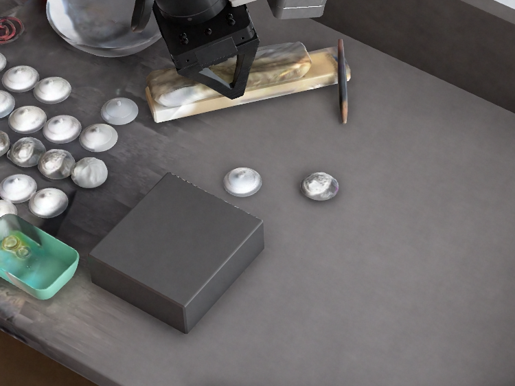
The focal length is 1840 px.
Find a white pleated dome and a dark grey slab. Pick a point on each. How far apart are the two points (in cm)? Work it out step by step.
White pleated dome: at (93, 177), depth ≈ 143.4 cm
Dark grey slab: at (136, 262), depth ≈ 134.9 cm
Difference in the image plane ≈ 7.7 cm
Depth difference = 143.4 - 134.9 = 8.5 cm
Distance = √(difference in the image plane² + depth difference²) = √(7.7² + 8.5²) = 11.5 cm
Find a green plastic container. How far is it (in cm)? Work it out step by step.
Pixel: (49, 255)
Edge pixels: (14, 285), (45, 232)
Span in the image = √((45 - 14)² + (285 - 232)²) = 61 px
Physical span ≈ 4.7 cm
Distance = focal length · physical span / span in the image = 1840 · 4.7 / 61 = 141.8 cm
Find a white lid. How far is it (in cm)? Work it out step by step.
Pixel: (88, 139)
Edge pixels: (79, 137), (117, 137)
Span in the image = 117 - 79 = 38 px
Physical span ≈ 3.0 cm
Distance = focal length · physical span / span in the image = 1840 · 3.0 / 38 = 145.3 cm
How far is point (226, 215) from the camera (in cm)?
137.9
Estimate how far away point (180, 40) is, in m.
1.392
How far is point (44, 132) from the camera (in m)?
1.476
